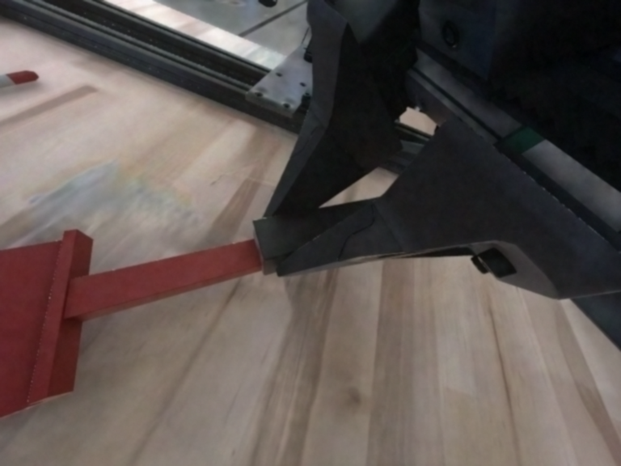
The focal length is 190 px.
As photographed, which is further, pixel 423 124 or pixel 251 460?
pixel 423 124

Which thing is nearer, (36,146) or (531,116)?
(531,116)

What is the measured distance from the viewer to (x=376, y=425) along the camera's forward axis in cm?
10.2

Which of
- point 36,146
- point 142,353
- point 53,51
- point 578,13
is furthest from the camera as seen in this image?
point 53,51

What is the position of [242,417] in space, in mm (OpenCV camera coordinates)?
(-33, 90, 92)

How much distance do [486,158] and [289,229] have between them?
6.6 cm

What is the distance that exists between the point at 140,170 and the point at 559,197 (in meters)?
0.21

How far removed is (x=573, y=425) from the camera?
0.12m

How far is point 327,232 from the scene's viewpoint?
0.06 metres

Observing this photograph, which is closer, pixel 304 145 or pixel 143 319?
pixel 304 145

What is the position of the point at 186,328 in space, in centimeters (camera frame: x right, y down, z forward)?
(-6.8, 5.3, 10.4)

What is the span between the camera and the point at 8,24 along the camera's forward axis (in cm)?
19.4

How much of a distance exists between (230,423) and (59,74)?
0.32m

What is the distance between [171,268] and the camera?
7.6 cm

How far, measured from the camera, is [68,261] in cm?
6.8

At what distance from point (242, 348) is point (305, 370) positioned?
0.04 meters

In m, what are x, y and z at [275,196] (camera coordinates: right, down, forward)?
(-0.015, -0.016, 0.083)

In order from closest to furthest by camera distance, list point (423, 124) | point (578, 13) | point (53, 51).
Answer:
point (578, 13) → point (53, 51) → point (423, 124)

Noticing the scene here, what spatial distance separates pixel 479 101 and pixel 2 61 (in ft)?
1.18

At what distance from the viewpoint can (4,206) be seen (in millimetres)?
113

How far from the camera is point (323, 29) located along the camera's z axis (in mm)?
51

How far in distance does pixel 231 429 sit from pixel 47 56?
14.01 inches

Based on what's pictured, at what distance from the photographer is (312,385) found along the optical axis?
0.341 ft
